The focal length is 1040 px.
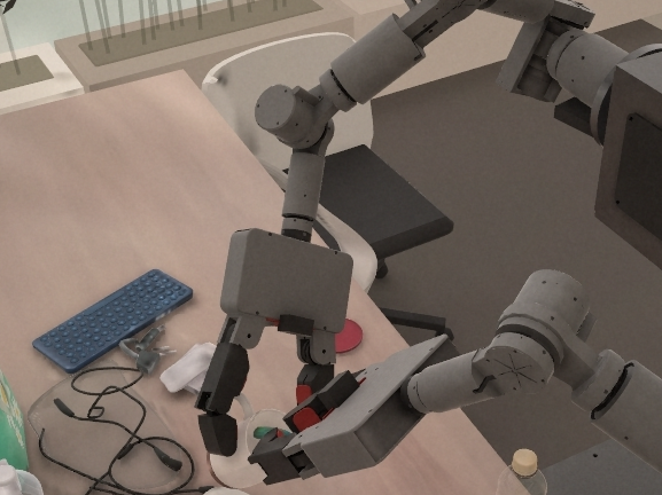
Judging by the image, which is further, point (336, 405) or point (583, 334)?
point (336, 405)

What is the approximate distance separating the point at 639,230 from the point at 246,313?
0.538 m

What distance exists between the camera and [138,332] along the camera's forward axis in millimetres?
1808

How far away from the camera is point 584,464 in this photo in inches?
78.13

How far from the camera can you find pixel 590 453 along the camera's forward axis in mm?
2006

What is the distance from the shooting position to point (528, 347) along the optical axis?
3.081 feet

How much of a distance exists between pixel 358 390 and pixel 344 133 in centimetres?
169.0

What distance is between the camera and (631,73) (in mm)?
1320

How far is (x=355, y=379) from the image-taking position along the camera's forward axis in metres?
1.187

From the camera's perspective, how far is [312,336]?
1.416m

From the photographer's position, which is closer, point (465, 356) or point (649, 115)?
point (465, 356)

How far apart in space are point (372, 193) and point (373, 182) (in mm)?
47

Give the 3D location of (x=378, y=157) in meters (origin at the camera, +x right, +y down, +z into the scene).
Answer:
(0.125, -0.240, 2.776)

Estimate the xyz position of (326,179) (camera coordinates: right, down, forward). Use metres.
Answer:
(-0.012, -0.177, 2.699)

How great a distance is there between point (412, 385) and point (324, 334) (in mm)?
370

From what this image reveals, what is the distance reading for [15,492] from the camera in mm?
1284
